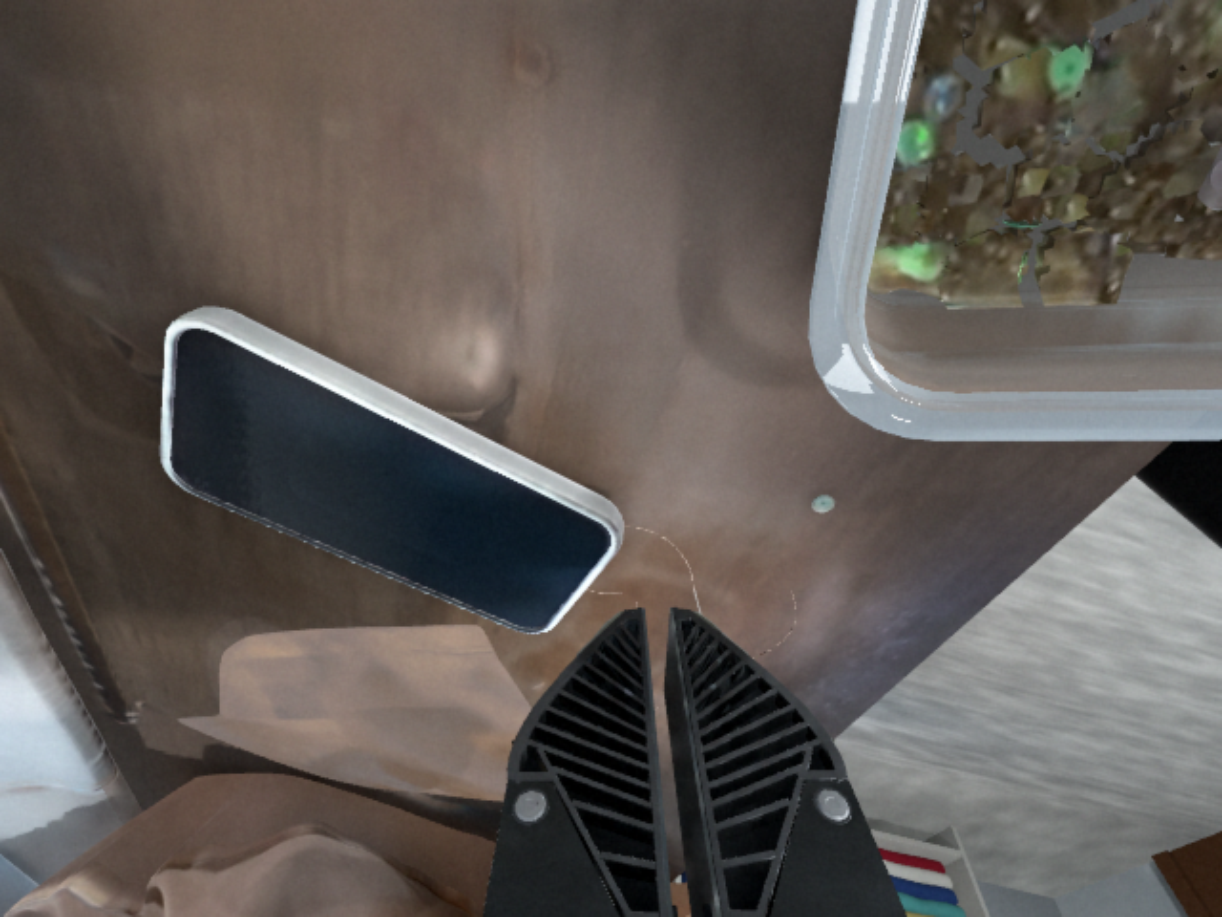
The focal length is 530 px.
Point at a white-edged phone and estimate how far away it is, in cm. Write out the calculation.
Position in the image: (304, 432)
Edges: (164, 377), (586, 588)
Apparent size = sqrt((586 - 164)^2 + (588 - 377)^2) = 472 px
Physical size: about 15.9 cm
Depth = focal length * physical size / apparent size = 530 * 15.9 / 472 = 17.9 cm
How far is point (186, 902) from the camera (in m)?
0.27
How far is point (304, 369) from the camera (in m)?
0.16
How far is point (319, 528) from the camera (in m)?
0.20
